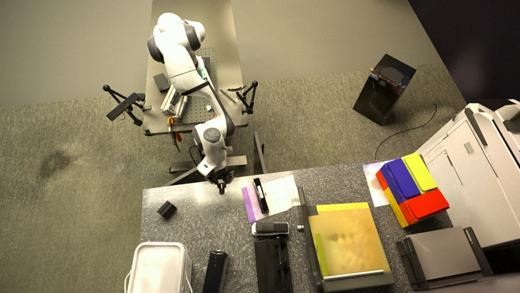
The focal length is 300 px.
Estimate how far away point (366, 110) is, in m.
2.62
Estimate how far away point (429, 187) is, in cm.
131.9
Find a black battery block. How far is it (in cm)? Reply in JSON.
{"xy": [167, 210], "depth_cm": 134.1}
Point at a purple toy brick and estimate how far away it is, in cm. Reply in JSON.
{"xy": [404, 192], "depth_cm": 130.6}
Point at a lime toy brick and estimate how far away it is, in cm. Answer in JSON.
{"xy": [410, 160], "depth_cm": 138.1}
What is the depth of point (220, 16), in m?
2.13
